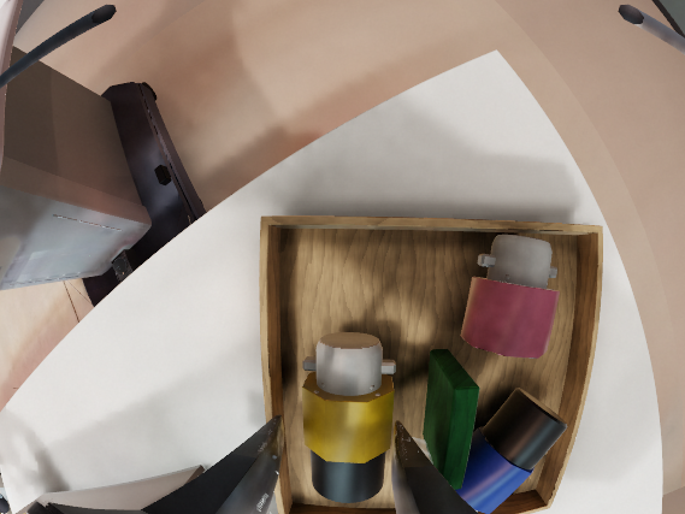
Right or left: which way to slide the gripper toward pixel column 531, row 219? right
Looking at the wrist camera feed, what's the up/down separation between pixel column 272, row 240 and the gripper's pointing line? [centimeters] 6.2 up
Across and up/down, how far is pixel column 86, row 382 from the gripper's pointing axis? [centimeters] 15.5 to the left, 2.2 down
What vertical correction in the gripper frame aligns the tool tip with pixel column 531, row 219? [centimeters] 6.9 up
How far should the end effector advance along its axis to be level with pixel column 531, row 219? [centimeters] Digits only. 3.9
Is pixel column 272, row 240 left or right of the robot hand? left
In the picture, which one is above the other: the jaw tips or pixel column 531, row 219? pixel column 531, row 219
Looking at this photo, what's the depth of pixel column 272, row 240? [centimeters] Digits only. 10.7
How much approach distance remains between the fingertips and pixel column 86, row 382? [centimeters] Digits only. 1.9
